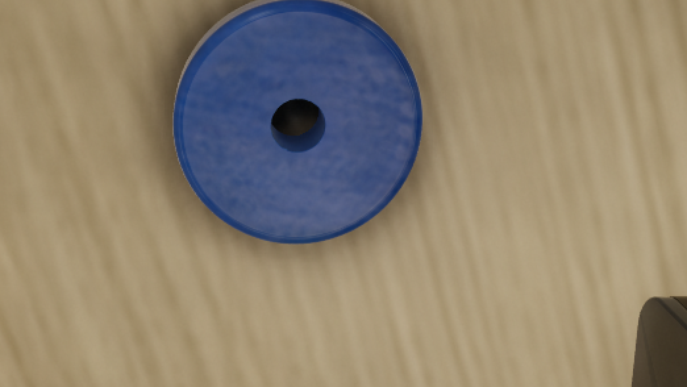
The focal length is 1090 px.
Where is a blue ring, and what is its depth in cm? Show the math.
Location: (377, 115)
Opposite edges: (172, 119), (422, 119)
Apparent size = 422 - 172 = 250 px
True size ~ 3.7 cm
Depth = focal length * true size / apparent size = 1090 * 3.7 / 250 = 16.1 cm
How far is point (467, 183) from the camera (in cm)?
17.5
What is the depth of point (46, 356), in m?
0.183
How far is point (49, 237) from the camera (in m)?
0.177
